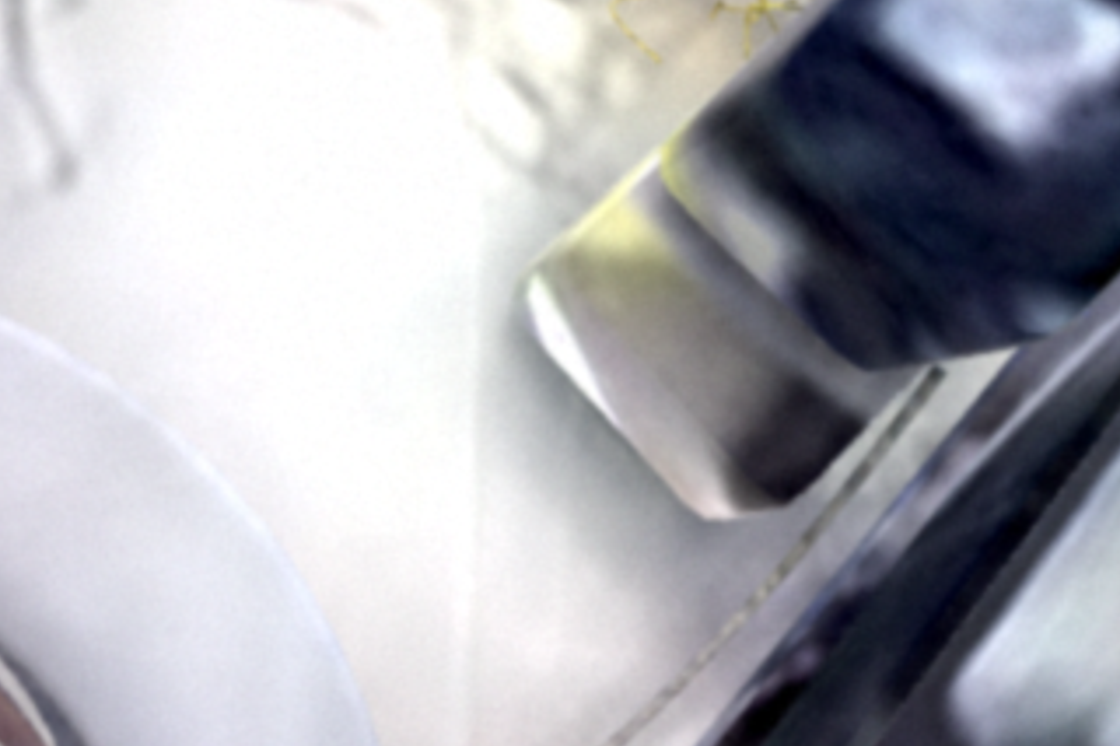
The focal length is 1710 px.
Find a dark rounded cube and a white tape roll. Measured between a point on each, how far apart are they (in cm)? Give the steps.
Dark rounded cube: pixel (939, 215), depth ≈ 24.2 cm
White tape roll: pixel (187, 712), depth ≈ 17.2 cm
Gap in the image plane ≈ 11.0 cm
Depth gap = 24.2 − 17.2 = 7.0 cm
Straight-line distance = √(gap in the image plane² + depth gap²) = √(11.0² + 7.0²) = 13.0 cm
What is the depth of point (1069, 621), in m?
0.250
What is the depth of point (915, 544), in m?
0.316
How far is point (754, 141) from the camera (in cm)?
25.1
